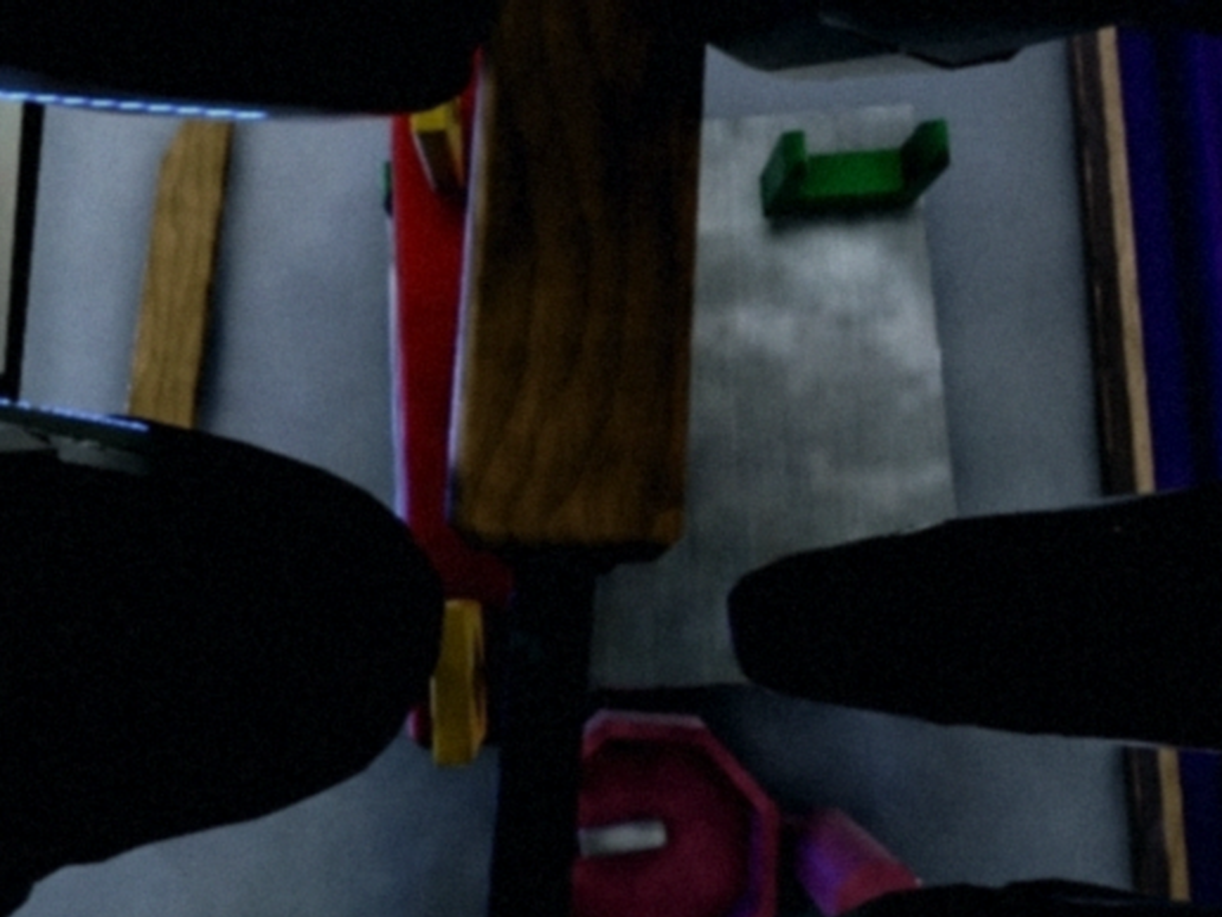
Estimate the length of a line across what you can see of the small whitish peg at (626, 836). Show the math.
Physical size ~ 2.0 cm
Opposite edges: (580, 843), (665, 831)
Size in pixels = sqrt((665 - 580)**2 + (843 - 831)**2) = 86 px
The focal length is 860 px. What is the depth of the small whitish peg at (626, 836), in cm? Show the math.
Depth = focal length * physical size / size in pixels = 860 * 2.0 / 86 = 20.0 cm
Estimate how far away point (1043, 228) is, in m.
0.22
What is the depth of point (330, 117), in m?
0.09
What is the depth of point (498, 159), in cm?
8.0
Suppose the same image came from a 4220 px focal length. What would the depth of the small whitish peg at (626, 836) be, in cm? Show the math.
Depth = focal length * physical size / size in pixels = 4220 * 2.0 / 86 = 98.1 cm
